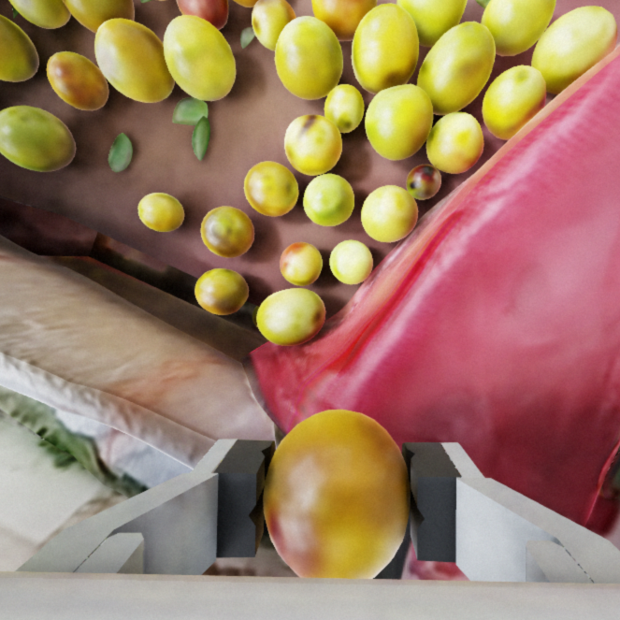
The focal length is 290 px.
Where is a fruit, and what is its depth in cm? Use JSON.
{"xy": [344, 465], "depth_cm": 5.9}
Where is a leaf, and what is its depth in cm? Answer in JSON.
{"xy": [123, 156], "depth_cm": 21.5}
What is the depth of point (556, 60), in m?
0.169
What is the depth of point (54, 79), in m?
0.186
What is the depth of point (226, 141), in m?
0.213
